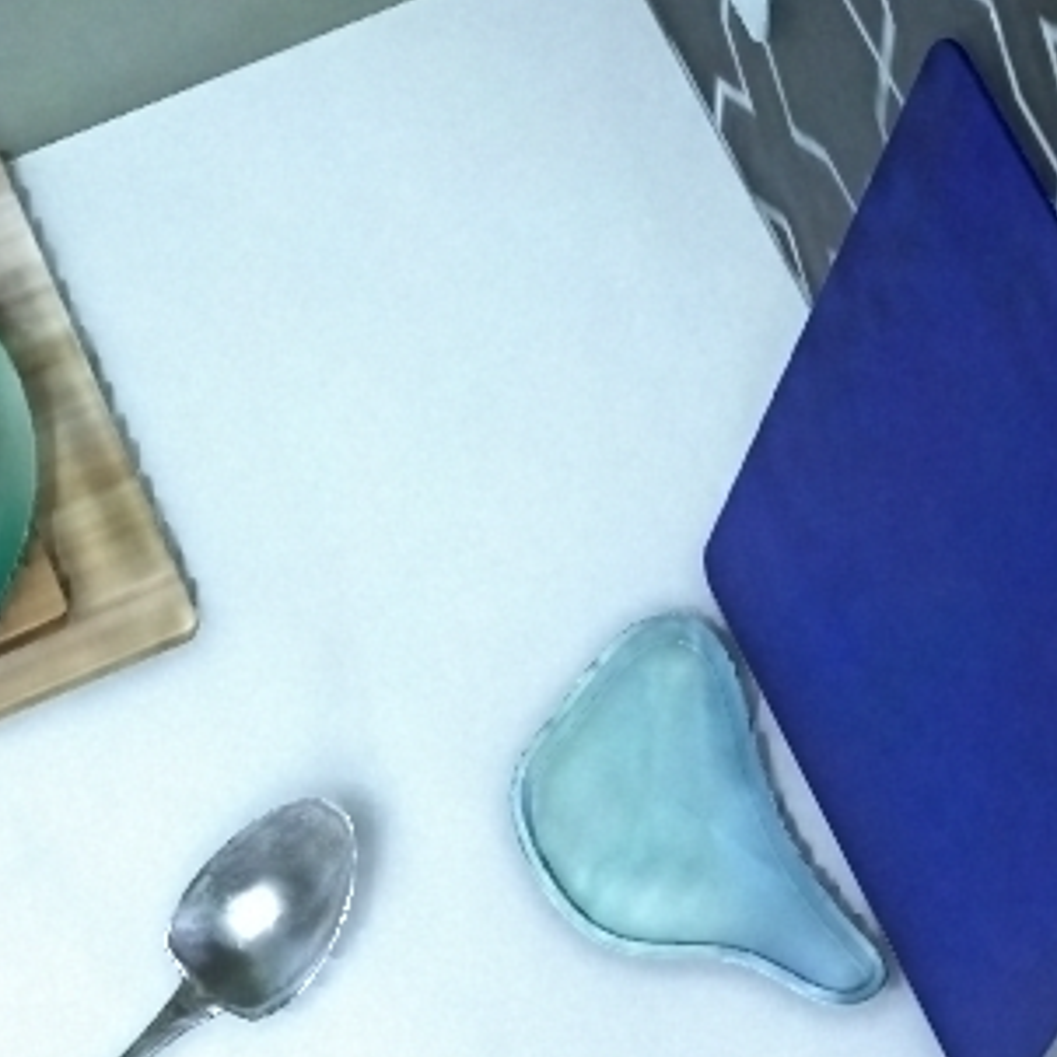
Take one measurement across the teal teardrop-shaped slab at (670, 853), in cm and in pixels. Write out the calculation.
Actual span ≈ 8.0 cm
Edge pixels: (560, 910), (773, 802)
Span in the image = √((773 − 560)² + (910 − 802)²) = 239 px
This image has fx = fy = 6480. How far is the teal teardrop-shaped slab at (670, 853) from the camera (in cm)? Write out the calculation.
Depth = focal length × actual span ÷ span in the image = 6480 × 8.0 ÷ 239 = 216.9 cm
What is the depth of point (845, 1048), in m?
2.12
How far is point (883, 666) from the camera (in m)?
2.08
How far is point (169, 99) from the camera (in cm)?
227.5
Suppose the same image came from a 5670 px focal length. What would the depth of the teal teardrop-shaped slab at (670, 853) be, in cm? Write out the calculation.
Depth = focal length × actual span ÷ span in the image = 5670 × 8.0 ÷ 239 = 189.8 cm
